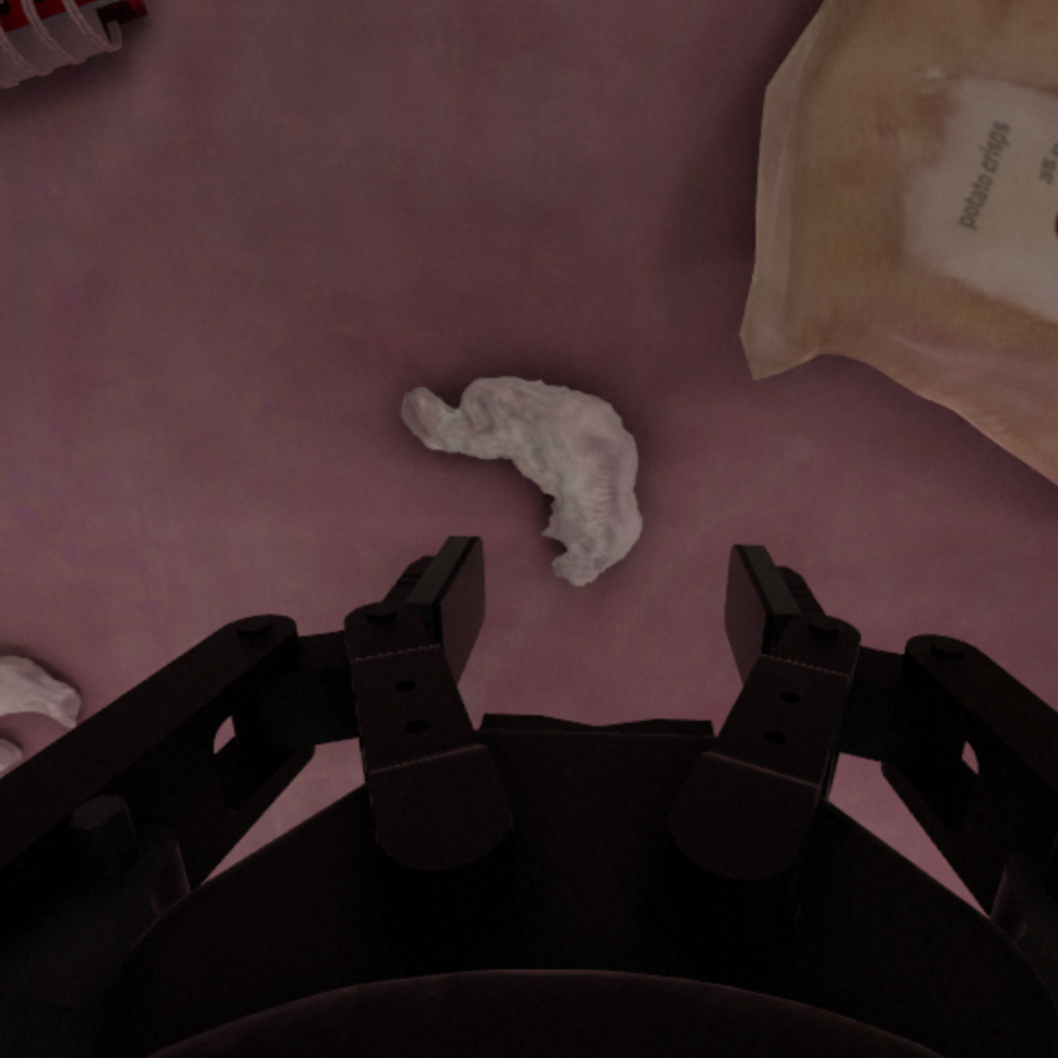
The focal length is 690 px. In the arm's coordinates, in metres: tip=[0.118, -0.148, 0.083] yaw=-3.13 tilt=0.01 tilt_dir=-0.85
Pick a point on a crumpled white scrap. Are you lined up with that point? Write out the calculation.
Crumpled white scrap: at (594, 439)
Spot straight below the gripper: (609, 534)
Error right in the image ≈ -0.005 m
Error up in the image ≈ 0.026 m
Image right, in the arm's axes = (cos(yaw), sin(yaw)) = (cos(-3.13), sin(-3.13)) = (-1.000, -0.012)
Image up, in the arm's axes = (-sin(yaw), cos(yaw)) = (0.012, -1.000)
Move = error right · image right + error up · image up = -0.005 · (-1.000, -0.012) + 0.026 · (0.012, -1.000) = (0.005, -0.026) m
Goal = tip + move = (0.118, -0.148) + (0.005, -0.026) = (0.123, -0.174) m
Distance to move = √(0.005² + (-0.026)²) = 0.026 m
Lined up (within 0.02 m)? 0.026 ≥ 0.02, so no
